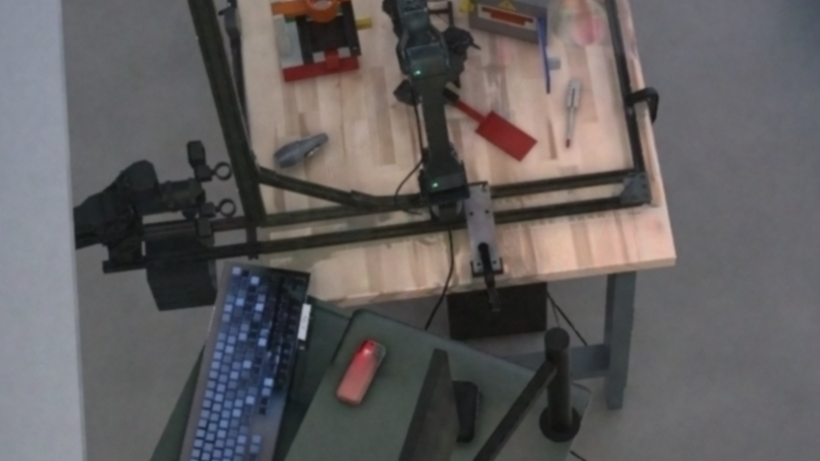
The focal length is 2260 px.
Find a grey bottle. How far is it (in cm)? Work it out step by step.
Position in the image: (311, 146)
Opposite edges: (292, 153), (328, 136)
Span in the image = sqrt((328 - 292)**2 + (153 - 136)**2) = 40 px
Physical span ~ 8.1 cm
Distance = focal length * physical span / span in the image = 2260 * 8.1 / 40 = 457.6 cm
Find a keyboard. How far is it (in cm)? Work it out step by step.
Position in the image: (226, 427)
Opposite edges: (201, 362), (288, 382)
Span in the image = sqrt((288 - 201)**2 + (382 - 362)**2) = 89 px
Physical span ~ 16.5 cm
Distance = focal length * physical span / span in the image = 2260 * 16.5 / 89 = 419.0 cm
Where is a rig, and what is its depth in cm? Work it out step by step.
Position in the image: (323, 43)
Opposite edges: (276, 35), (370, 18)
Span in the image = sqrt((370 - 276)**2 + (35 - 18)**2) = 96 px
Physical span ~ 18.7 cm
Distance = focal length * physical span / span in the image = 2260 * 18.7 / 96 = 440.2 cm
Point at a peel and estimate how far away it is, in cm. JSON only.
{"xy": [494, 131], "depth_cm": 435.8}
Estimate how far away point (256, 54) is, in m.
4.489
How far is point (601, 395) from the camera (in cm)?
499.0
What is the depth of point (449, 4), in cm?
446.3
